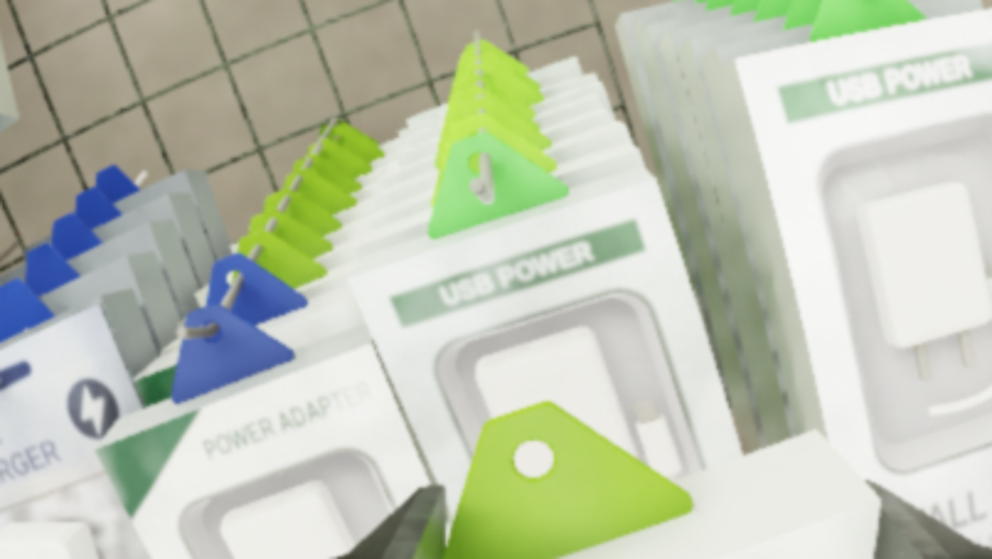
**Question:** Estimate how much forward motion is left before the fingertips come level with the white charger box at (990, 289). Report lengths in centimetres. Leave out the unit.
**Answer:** 13.0

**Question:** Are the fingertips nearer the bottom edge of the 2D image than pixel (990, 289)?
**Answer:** yes

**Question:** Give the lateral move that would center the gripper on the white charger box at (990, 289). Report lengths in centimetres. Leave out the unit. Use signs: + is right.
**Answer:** +11.9

